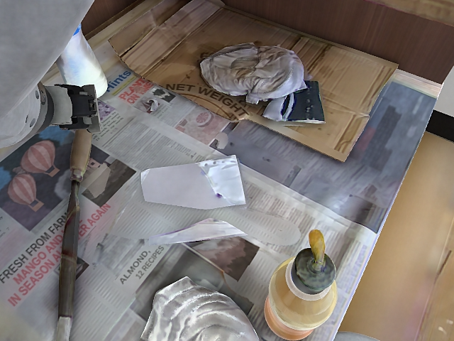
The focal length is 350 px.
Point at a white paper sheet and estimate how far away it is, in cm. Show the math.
Location: (219, 189)
Edges: (143, 195), (241, 179)
Size in pixels = √((241 - 143)² + (195 - 179)²) = 99 px
Real size ≈ 13.6 cm
Depth = focal length × real size / size in pixels = 350 × 13.6 / 99 = 48.1 cm
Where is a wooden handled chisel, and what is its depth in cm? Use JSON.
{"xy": [78, 157], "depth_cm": 47.9}
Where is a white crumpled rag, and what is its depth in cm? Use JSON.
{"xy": [270, 70], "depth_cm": 57.4}
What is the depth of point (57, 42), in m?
0.15
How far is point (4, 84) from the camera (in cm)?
15.5
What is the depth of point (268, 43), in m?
0.65
